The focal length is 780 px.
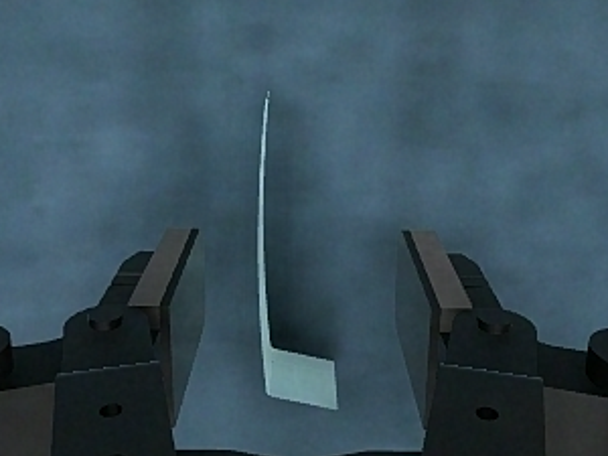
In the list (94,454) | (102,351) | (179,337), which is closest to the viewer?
(94,454)

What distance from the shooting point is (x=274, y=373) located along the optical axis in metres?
0.174

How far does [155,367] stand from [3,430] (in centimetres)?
3.0

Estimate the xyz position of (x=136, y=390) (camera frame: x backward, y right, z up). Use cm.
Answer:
(-9.0, -1.9, -1.8)

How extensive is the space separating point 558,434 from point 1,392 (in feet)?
0.252

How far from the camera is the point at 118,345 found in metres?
0.109

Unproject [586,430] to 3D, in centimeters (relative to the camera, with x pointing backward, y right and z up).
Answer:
(-11.0, 3.9, -2.8)

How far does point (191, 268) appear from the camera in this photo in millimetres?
143

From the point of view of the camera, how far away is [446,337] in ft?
0.400

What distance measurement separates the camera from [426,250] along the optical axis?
0.471 ft

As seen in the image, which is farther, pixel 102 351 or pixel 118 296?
pixel 118 296

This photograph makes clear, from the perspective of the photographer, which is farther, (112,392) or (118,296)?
(118,296)

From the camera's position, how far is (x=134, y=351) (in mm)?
107

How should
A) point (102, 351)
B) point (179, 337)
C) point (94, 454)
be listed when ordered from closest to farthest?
1. point (94, 454)
2. point (102, 351)
3. point (179, 337)

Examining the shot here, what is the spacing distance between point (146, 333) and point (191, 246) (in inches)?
1.36

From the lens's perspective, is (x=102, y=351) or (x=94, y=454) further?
(x=102, y=351)

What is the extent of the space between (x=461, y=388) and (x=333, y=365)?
0.094 metres

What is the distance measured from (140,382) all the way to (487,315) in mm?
52

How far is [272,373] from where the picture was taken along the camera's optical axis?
174 millimetres

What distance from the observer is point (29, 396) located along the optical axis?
4.28 inches

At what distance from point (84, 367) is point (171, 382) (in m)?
0.026

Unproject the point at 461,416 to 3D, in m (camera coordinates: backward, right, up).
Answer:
(-0.085, 0.017, -0.020)

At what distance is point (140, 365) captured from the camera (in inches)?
3.72
